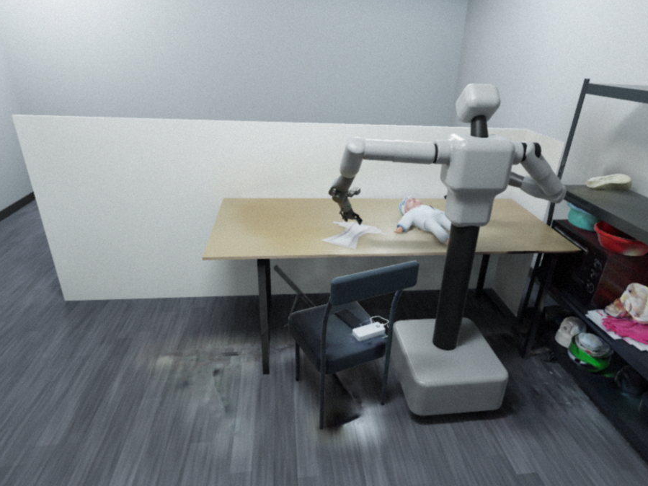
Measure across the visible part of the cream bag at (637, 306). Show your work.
Physical size ≈ 18.5 cm
Edges: (633, 319), (646, 286)
Apparent size = √((646 − 633)² + (319 − 286)²) = 35 px
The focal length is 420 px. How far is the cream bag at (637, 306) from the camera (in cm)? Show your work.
Depth = focal length × physical size ÷ apparent size = 420 × 18.5 ÷ 35 = 222.0 cm
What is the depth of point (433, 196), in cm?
289.6
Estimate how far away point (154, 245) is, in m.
2.78
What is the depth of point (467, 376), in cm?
199.5
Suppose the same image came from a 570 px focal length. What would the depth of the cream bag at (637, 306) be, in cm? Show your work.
Depth = focal length × physical size ÷ apparent size = 570 × 18.5 ÷ 35 = 301.3 cm
